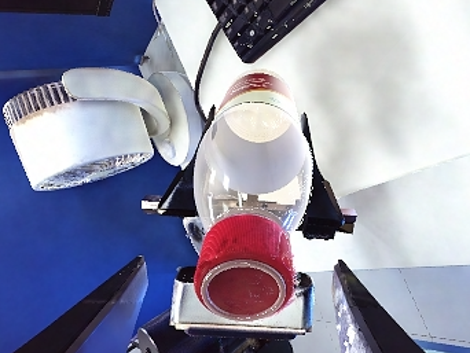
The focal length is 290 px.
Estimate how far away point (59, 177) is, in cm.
45.7
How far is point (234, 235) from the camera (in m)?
0.088
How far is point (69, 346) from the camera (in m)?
0.064
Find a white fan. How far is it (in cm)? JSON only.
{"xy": [81, 149], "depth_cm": 43.8}
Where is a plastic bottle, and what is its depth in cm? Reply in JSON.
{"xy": [245, 139], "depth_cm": 12.6}
